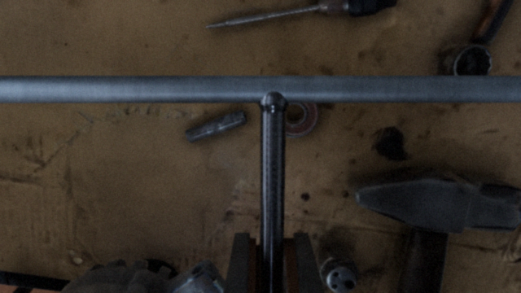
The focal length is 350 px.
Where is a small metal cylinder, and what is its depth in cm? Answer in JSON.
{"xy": [225, 120], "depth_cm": 29.1}
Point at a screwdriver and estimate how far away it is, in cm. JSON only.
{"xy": [357, 6], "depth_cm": 25.6}
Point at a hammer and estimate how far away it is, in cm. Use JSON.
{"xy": [478, 207], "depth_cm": 27.4}
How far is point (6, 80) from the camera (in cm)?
9.0
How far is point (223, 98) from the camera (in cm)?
9.1
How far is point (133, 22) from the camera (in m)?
0.283
